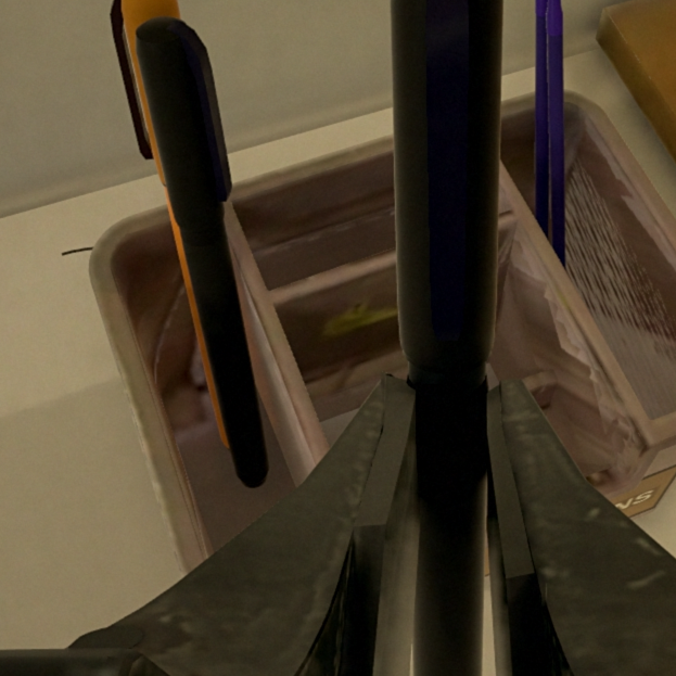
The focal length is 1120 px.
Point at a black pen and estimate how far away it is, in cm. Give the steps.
Pixel: (219, 289)
Edges: (208, 359), (249, 351)
Apparent size = sqrt((249 - 208)^2 + (359 - 351)^2) = 42 px
True size: about 1.0 cm
Distance = focal length * true size / apparent size = 1120 * 1.0 / 42 = 26.7 cm
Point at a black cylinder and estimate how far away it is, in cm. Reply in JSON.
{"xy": [456, 52], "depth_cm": 11.1}
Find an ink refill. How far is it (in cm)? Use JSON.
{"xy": [559, 158], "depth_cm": 30.0}
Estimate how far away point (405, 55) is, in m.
0.12
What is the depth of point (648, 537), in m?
0.09
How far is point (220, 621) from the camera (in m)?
0.08
